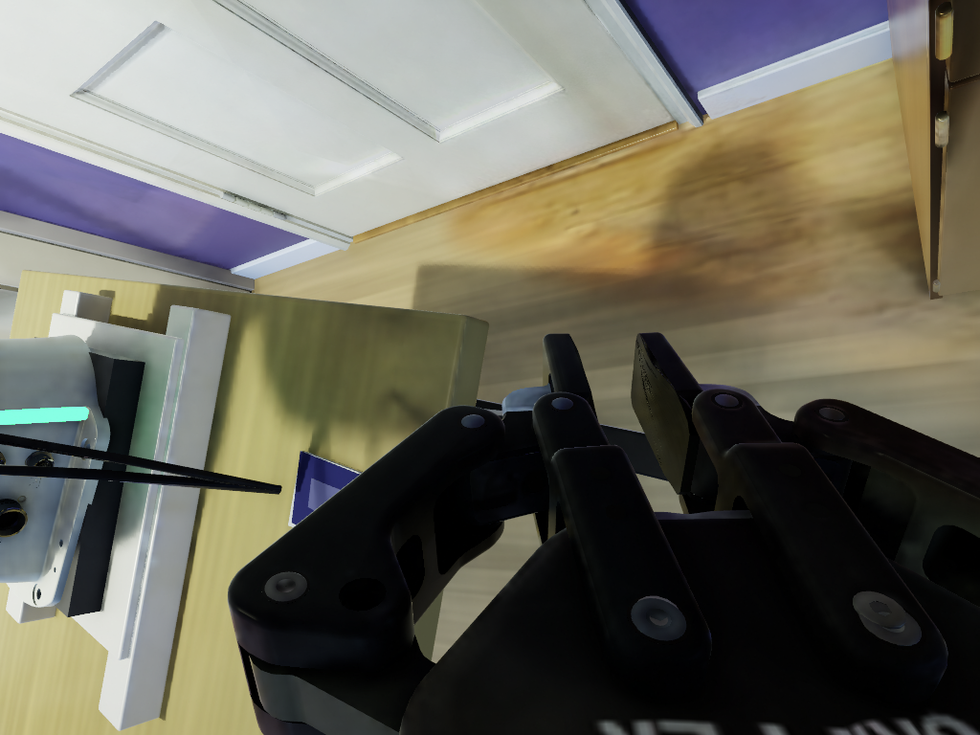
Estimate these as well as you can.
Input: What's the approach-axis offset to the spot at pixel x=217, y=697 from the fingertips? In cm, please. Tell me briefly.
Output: 15.8 cm along the approach axis.
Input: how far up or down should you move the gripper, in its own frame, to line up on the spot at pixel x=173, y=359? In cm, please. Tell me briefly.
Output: It's 12.7 cm down in the gripper's frame.
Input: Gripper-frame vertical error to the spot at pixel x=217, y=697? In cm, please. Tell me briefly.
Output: It's 34.6 cm down.
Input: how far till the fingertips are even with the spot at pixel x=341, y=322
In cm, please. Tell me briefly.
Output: It's 24.5 cm.
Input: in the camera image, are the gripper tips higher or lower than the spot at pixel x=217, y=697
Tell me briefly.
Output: The gripper tips are higher in the camera image.
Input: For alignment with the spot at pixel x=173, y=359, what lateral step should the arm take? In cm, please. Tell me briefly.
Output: For the spot at pixel x=173, y=359: 26.7 cm left.
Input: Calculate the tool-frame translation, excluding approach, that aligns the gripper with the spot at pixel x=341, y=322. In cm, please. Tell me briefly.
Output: Shift 12.7 cm left and 8.4 cm down.
